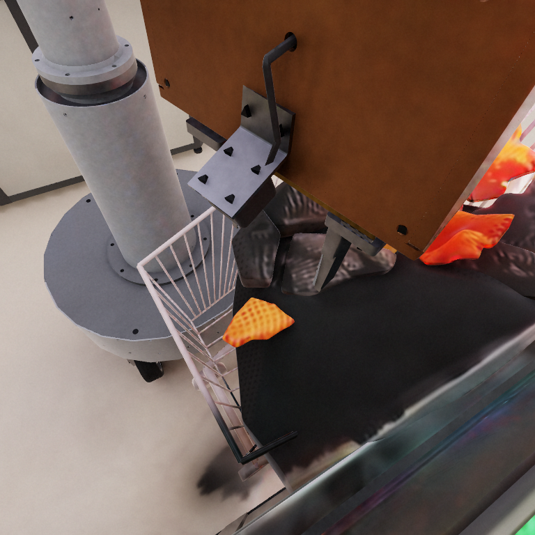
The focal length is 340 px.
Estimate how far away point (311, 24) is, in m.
0.10
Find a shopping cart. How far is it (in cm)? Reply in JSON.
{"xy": [255, 462], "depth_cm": 78.2}
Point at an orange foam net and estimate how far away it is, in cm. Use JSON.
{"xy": [270, 320], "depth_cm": 37.7}
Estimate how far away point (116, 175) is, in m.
0.58
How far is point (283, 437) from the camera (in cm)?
36.9
